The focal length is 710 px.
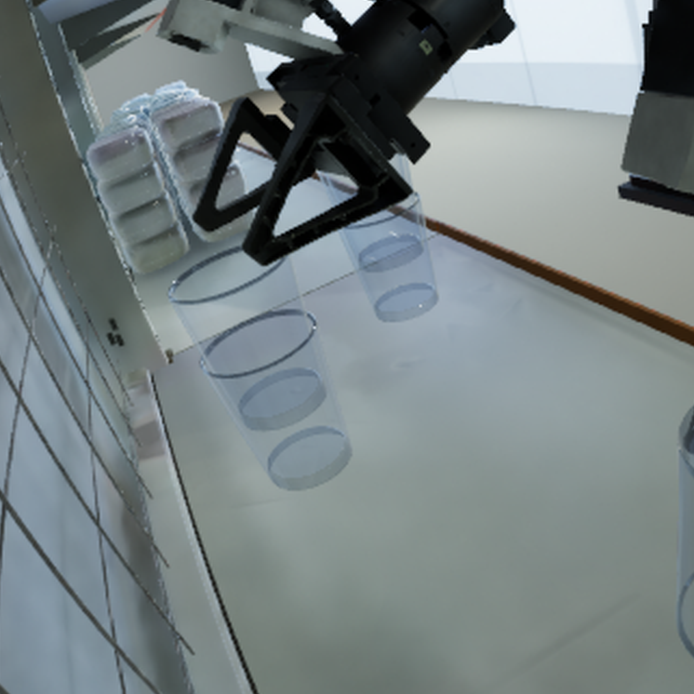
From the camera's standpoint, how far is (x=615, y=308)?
0.446 m

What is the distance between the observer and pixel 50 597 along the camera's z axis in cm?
26.9

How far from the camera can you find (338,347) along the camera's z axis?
53.5 centimetres

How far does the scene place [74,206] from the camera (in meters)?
0.535

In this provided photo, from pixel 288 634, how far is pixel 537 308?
0.291 m

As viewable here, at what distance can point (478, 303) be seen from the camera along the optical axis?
0.522 metres

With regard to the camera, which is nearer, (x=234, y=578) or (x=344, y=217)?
(x=344, y=217)

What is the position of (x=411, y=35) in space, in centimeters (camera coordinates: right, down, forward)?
(3.0, -15.8, 33.5)

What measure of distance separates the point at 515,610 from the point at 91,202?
1.445ft

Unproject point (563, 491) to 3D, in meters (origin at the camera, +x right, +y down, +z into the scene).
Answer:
(0.102, 0.072, 0.326)

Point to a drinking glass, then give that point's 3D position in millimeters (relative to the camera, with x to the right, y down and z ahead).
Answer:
(236,303), at (-53, -20, 334)

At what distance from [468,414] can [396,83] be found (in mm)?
191

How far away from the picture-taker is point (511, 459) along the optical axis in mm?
360

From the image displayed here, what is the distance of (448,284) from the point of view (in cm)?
56.8

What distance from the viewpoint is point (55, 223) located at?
534mm

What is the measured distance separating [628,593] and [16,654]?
9.07 inches
